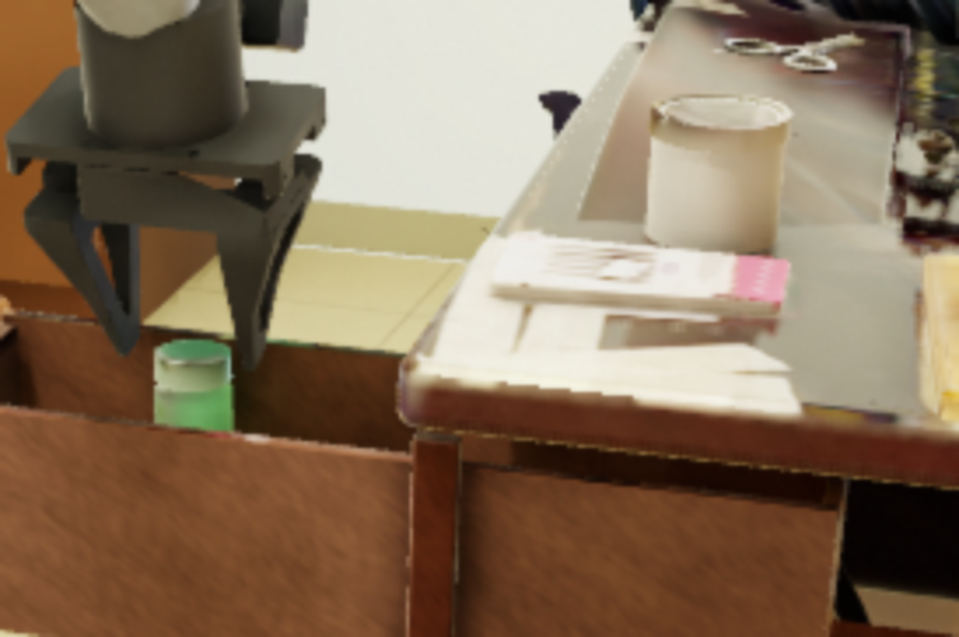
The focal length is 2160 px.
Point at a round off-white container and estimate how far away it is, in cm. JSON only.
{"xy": [705, 208], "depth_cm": 80.8}
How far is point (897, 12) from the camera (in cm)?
113.9
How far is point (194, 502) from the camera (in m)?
0.773
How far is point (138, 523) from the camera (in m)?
0.782
